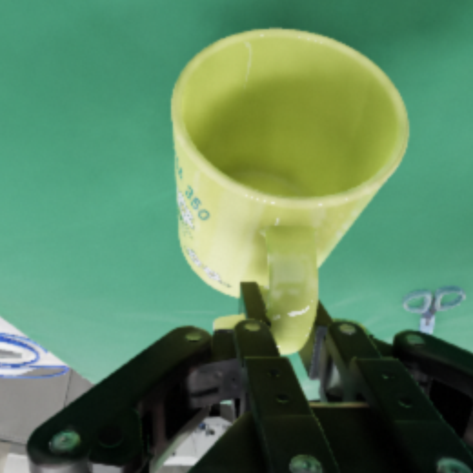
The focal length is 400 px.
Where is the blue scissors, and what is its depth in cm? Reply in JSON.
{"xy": [430, 315], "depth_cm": 50.4}
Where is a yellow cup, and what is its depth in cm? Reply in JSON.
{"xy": [273, 119], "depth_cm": 20.6}
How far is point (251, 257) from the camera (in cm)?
16.5
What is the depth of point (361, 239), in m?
0.38
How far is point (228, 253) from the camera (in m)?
0.17
